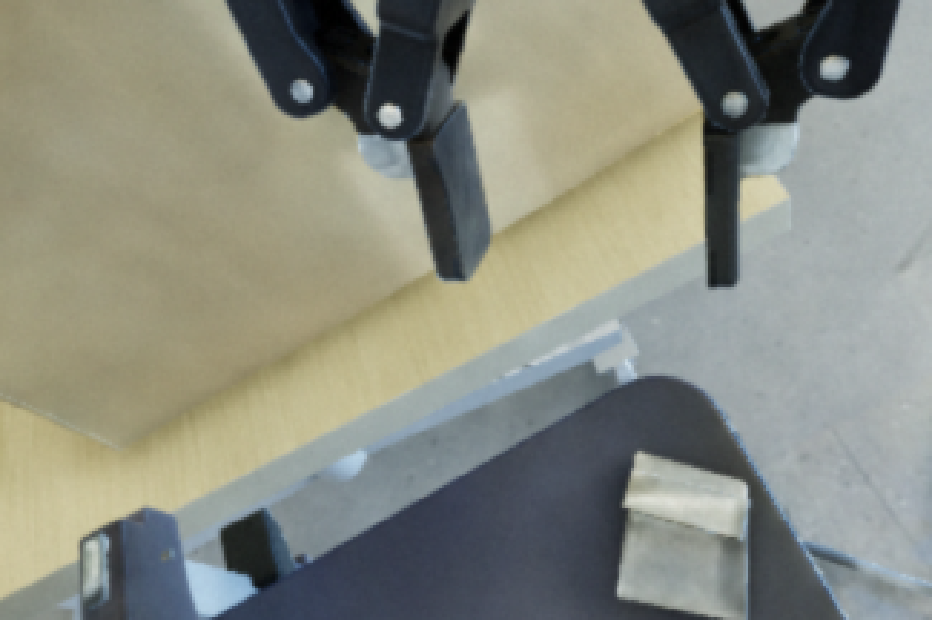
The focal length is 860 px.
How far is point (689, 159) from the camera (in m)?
0.419
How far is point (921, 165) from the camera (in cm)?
122.0
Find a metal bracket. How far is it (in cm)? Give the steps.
Pixel: (675, 535)
Opposite edges: (680, 610), (690, 465)
Apparent size = √((690 - 680)² + (610 - 465)²) = 145 px
Actual size ≈ 4.2 cm
Distance = focal length × actual size / apparent size = 860 × 4.2 / 145 = 24.9 cm
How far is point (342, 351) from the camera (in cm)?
40.1
